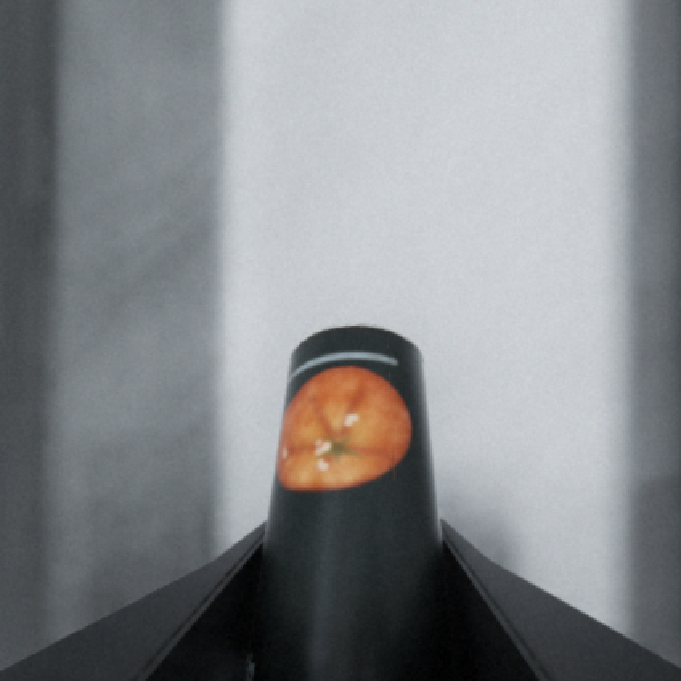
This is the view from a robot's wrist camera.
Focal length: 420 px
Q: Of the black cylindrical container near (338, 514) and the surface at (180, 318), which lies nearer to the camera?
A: the black cylindrical container near (338, 514)
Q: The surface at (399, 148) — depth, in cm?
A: 19.0 cm
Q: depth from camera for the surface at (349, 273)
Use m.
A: 0.197 m
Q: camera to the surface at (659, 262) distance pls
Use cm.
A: 14.8 cm
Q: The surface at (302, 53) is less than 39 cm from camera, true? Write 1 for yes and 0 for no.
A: 1
